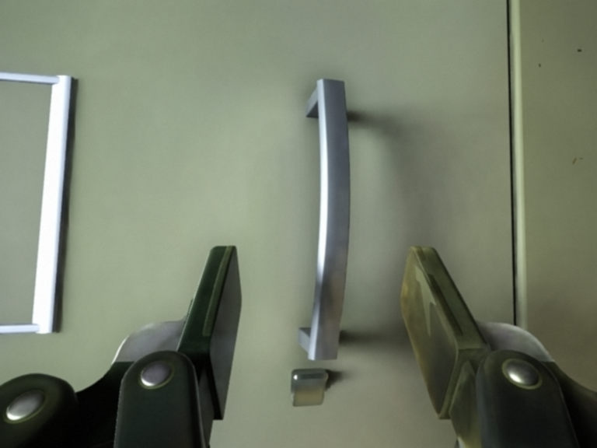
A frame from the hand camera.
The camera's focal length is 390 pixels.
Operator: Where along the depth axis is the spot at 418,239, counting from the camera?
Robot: Seen from the camera, the spot at 418,239 lies at a depth of 15.9 cm.
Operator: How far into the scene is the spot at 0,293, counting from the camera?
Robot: The camera is separated from the spot at 0,293 by 12.5 cm.
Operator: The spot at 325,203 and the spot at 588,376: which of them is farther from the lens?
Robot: Of the pair the spot at 325,203 and the spot at 588,376, the one farther out is the spot at 588,376.
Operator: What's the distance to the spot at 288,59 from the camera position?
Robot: The distance between the lens and the spot at 288,59 is 15.2 cm.
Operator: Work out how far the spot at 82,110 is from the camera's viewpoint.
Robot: From the lens, the spot at 82,110 is about 13.4 cm away.
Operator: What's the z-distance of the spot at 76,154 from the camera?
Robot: The distance from the camera to the spot at 76,154 is 13.3 cm.
